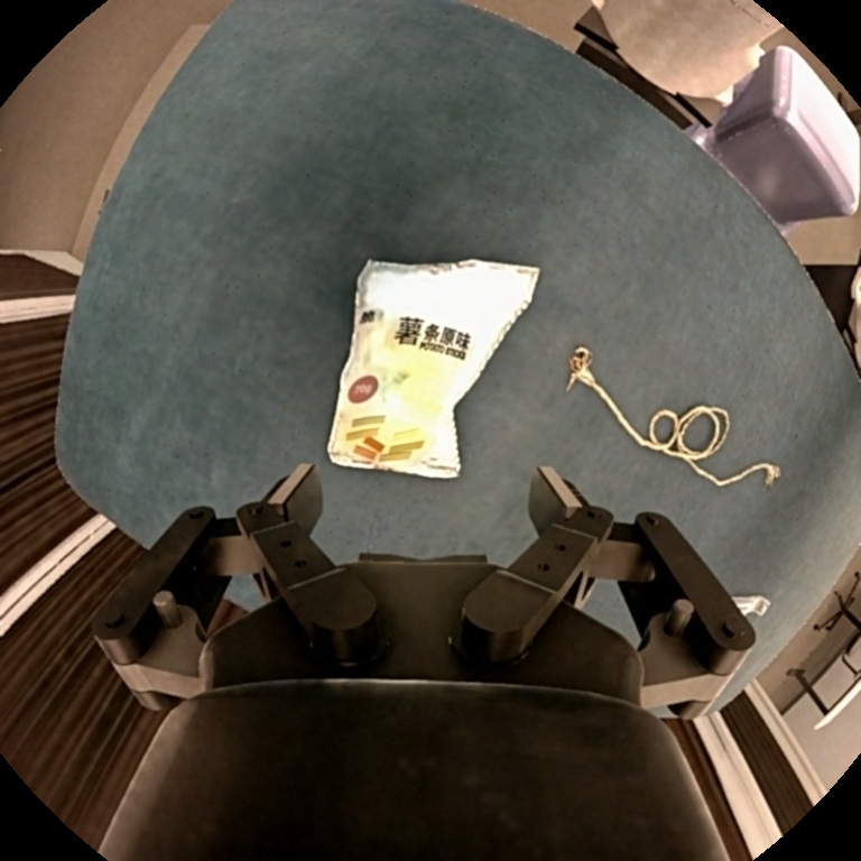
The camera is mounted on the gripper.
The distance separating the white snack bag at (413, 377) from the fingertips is 109 millimeters.
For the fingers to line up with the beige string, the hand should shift 131 millimeters right.
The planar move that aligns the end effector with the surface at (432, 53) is 3 millimeters right and 326 millimeters up.
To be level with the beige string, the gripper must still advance 154 millimeters.
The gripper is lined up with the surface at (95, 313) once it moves 362 millimeters left and 109 millimeters up.
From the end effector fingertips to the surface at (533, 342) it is 186 millimeters.
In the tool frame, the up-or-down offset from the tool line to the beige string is 27 millimeters up.
